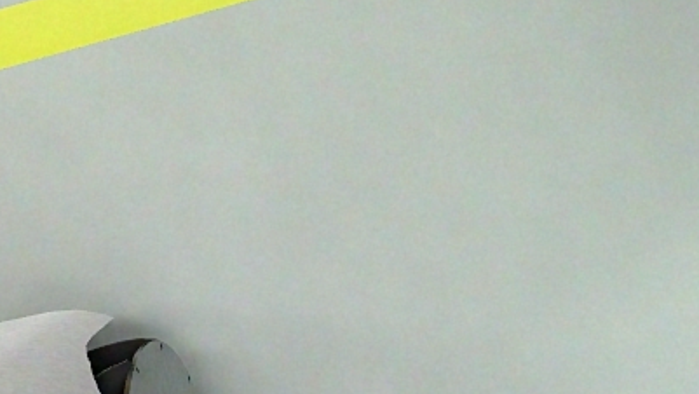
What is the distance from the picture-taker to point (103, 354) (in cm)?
65.4

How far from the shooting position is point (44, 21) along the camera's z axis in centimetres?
74.3

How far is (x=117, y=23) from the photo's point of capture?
74.0 cm

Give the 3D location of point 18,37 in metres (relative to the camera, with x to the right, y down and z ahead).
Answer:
(-0.256, -0.123, 0.745)

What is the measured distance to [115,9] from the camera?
0.74 m

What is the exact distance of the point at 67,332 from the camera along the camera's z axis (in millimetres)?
652

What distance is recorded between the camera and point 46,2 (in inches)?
29.16

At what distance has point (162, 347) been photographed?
0.69 meters

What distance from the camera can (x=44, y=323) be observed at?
672mm

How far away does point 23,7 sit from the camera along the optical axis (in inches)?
29.22
